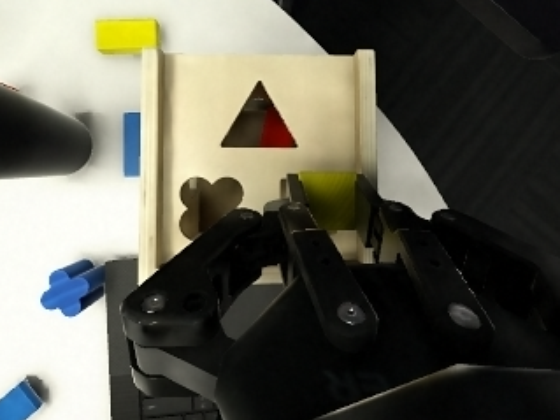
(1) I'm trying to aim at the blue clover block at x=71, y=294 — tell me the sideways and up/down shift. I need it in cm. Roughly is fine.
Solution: left by 20 cm and down by 13 cm
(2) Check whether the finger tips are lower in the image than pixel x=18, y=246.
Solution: no
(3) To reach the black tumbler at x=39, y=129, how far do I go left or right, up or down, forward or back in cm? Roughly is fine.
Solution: left by 20 cm, up by 2 cm and forward by 8 cm
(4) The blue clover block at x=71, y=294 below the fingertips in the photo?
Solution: yes
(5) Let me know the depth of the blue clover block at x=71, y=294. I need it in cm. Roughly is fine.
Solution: 27 cm
